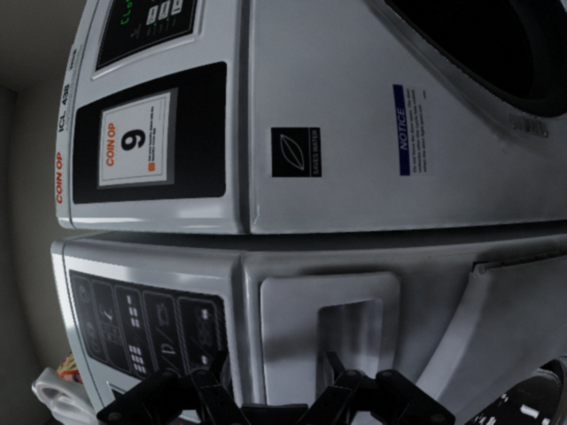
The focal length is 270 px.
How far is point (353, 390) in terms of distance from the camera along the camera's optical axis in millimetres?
104

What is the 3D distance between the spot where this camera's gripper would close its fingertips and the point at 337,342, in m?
0.049

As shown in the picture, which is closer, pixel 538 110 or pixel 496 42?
pixel 538 110

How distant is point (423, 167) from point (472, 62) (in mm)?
731

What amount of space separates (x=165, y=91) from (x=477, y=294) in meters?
0.297

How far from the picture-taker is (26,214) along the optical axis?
1034 millimetres

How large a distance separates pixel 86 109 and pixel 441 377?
0.416m

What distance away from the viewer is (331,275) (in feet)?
0.542

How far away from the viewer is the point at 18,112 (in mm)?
1000

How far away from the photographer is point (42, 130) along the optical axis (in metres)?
1.003

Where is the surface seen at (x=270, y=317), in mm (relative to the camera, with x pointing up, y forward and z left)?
(-68, 165, 8)

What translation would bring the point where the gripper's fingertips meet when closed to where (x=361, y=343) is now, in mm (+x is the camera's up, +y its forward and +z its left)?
(6, 9, -63)

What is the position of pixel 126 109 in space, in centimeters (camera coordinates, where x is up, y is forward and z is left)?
(9.6, 20.7, 14.6)

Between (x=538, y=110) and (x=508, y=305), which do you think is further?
(x=538, y=110)

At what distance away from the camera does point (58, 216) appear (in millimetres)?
241

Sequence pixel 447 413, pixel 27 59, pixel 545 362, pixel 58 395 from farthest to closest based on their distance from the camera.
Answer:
1. pixel 27 59
2. pixel 58 395
3. pixel 545 362
4. pixel 447 413

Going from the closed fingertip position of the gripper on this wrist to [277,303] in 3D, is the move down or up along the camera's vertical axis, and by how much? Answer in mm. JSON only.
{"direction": "up", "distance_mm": 47}

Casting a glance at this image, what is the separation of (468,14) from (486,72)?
0.175 metres

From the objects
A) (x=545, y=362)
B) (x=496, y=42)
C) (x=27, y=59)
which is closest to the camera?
(x=545, y=362)

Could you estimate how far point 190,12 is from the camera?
188 millimetres

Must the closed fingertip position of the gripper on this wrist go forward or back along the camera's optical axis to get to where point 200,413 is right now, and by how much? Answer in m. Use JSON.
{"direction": "back", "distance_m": 0.060}

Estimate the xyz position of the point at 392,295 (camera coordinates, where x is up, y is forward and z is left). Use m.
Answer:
(-0.056, 0.164, -0.074)

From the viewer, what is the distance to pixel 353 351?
0.184 meters

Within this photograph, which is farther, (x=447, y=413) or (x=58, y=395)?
(x=58, y=395)

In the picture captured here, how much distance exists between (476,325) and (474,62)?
800 millimetres

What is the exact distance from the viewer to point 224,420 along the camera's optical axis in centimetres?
7.5

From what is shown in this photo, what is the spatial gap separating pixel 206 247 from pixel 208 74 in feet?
0.474
